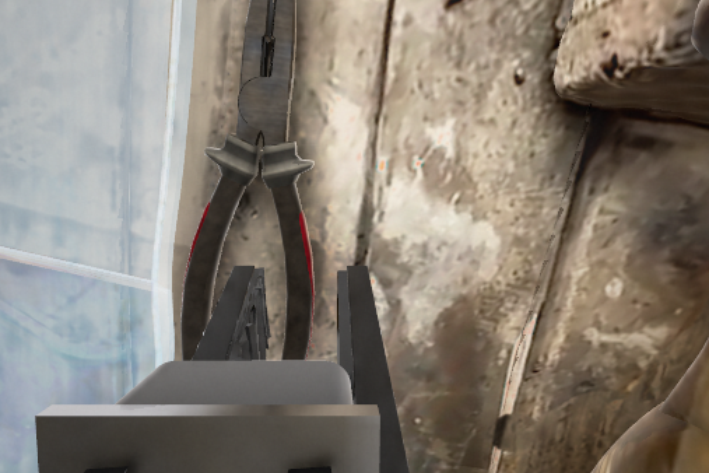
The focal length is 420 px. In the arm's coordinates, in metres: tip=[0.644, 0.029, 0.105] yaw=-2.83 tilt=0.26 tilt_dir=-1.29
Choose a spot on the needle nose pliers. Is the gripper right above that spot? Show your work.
Needle nose pliers: at (258, 90)
Where the gripper would land: (306, 278)
Offset right in the image ≈ -0.017 m
Offset up in the image ≈ 0.069 m
Image right, in the arm's axes = (cos(yaw), sin(yaw)) = (cos(-2.83), sin(-2.83)) = (-0.952, -0.307)
Image up, in the arm's axes = (-sin(yaw), cos(yaw)) = (0.307, -0.952)
Move = offset right * image right + offset up * image up = -0.017 * (-0.952, -0.307) + 0.069 * (0.307, -0.952) = (0.037, -0.060) m
Goal = tip + move = (0.644, 0.029) + (0.037, -0.060) = (0.681, -0.031) m
Distance to move = sqrt(0.037^2 + (-0.060)^2) = 0.070 m
Lined up (within 0.02 m)? 0.070 >= 0.02, so no
